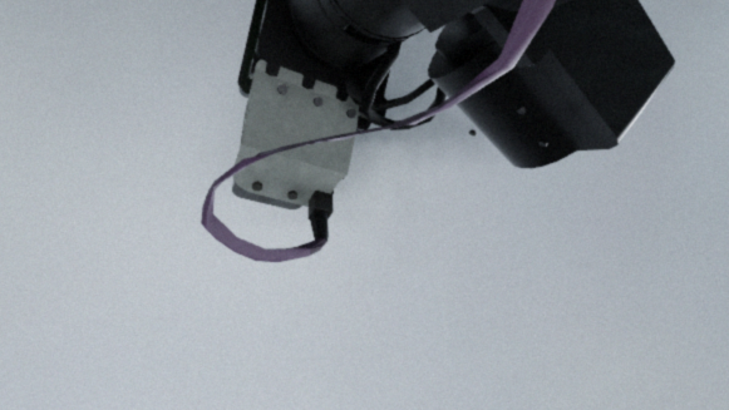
**Question:** Can you tell me which is farther away, the spot at pixel x=315, y=109 or the spot at pixel x=633, y=42?
**Answer:** spot at pixel x=315, y=109

**Question:** Can you tell me which is farther away, the spot at pixel x=492, y=69 or the spot at pixel x=353, y=112?
**Answer:** spot at pixel x=353, y=112

**Question:** Can you tell me which is farther away, the spot at pixel x=279, y=62 or the spot at pixel x=621, y=115?
**Answer:** spot at pixel x=279, y=62

**Question:** Give the depth of the spot at pixel x=615, y=34 relative to the camera. Answer in millimeters. Number only.
**Answer:** 145

**Question:** Distance between the spot at pixel x=492, y=69 and the spot at pixel x=621, y=115 please
Answer in millimeters. Number only.
**Answer:** 98

**Question:** Please give distance of the spot at pixel x=279, y=62 from the spot at pixel x=315, y=109. Answer in millimeters. Number only.
**Answer:** 30

